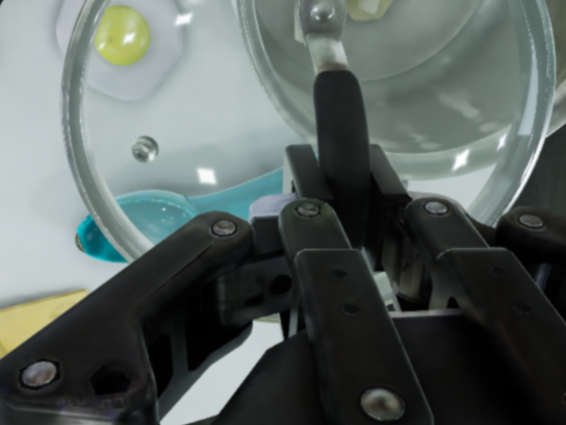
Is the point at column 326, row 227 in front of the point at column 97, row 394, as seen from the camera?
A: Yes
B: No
B
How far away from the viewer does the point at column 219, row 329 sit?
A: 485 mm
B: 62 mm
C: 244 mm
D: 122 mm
D
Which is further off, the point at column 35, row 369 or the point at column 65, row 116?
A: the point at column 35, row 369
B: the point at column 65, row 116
B
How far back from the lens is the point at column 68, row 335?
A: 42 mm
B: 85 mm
B
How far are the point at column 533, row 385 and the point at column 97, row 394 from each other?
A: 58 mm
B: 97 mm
A
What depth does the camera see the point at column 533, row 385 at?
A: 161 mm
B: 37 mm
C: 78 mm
C
